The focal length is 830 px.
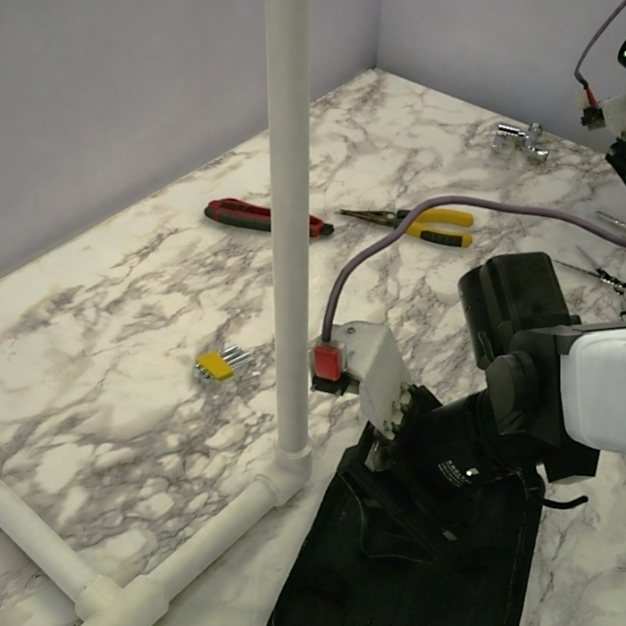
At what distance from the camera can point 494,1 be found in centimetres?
120.5

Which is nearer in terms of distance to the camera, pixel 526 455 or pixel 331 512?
pixel 526 455

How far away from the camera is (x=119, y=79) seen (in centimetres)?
94.5

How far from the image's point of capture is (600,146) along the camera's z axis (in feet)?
4.003

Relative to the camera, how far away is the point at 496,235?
3.337 feet

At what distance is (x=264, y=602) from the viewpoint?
64.5 centimetres

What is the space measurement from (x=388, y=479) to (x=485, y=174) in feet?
2.187

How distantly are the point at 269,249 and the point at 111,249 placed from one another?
0.183 m

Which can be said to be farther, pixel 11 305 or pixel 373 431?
pixel 11 305

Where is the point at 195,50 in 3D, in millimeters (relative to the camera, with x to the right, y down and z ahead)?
(-145, -323, 1024)

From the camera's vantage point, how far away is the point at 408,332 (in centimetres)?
88.0

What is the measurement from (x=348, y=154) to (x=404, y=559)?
634 millimetres

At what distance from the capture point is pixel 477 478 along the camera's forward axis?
534 millimetres

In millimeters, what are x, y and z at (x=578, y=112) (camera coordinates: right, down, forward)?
(386, -293, 1214)

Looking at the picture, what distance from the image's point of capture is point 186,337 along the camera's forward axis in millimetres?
861

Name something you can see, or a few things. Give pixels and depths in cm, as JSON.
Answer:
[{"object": "yellow hex key holder", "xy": [212, 368], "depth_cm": 81.7}, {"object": "silver scissors", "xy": [614, 285], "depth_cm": 94.5}, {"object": "silver metal faucet", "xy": [530, 140], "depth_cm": 115.3}]

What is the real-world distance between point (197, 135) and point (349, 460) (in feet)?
2.197

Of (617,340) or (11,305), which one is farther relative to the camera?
(11,305)
